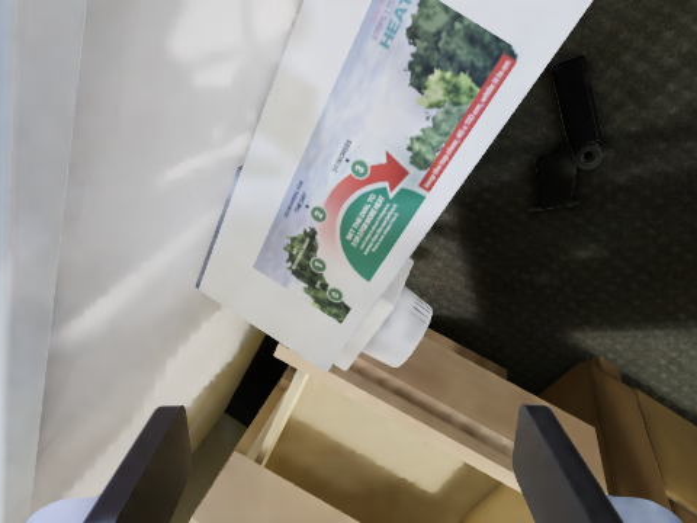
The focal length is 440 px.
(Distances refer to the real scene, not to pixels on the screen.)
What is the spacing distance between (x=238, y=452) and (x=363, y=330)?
379 millimetres

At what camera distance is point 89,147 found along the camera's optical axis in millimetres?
157

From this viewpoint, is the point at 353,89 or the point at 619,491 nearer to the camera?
the point at 353,89

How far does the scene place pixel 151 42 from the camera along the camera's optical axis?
6.08 inches

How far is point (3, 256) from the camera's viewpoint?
0.430 ft

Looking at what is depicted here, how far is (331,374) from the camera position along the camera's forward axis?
46.9cm

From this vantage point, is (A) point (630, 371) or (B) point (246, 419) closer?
(A) point (630, 371)

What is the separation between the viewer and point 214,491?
533 millimetres

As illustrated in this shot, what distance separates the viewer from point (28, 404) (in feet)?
0.628

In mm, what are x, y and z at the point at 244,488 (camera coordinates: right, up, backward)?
(-128, -280, -548)

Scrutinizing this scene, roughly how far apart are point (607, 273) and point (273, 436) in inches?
27.28

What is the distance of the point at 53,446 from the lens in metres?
0.284

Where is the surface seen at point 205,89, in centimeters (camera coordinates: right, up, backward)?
(-6.5, 7.8, -20.2)

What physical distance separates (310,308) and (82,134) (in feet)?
0.662

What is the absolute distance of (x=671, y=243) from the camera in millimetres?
800

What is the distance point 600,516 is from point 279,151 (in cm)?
24.2

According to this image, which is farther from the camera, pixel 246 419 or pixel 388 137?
pixel 246 419
